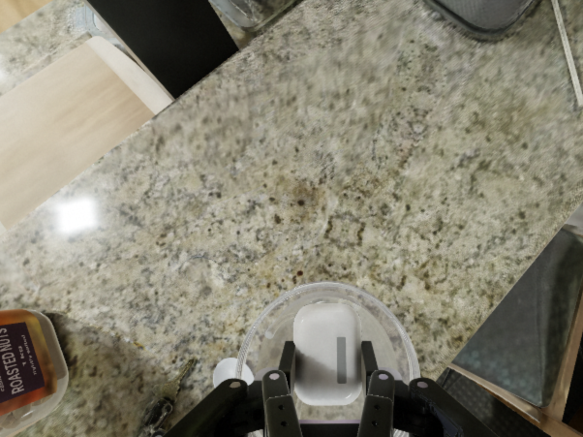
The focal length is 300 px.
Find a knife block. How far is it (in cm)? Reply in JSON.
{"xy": [184, 35], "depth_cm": 43.8}
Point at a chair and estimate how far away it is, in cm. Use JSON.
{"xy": [531, 329], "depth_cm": 66.5}
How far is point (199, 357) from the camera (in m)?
0.34
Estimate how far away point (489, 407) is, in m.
1.17
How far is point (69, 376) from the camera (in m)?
0.34
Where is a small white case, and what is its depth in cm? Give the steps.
Pixel: (319, 360)
Opposite edges: (295, 354), (361, 354)
Apparent span = 361 - 295 = 66 px
True span ≈ 4.1 cm
Depth = focal length * true span / apparent span = 300 * 4.1 / 66 = 18.6 cm
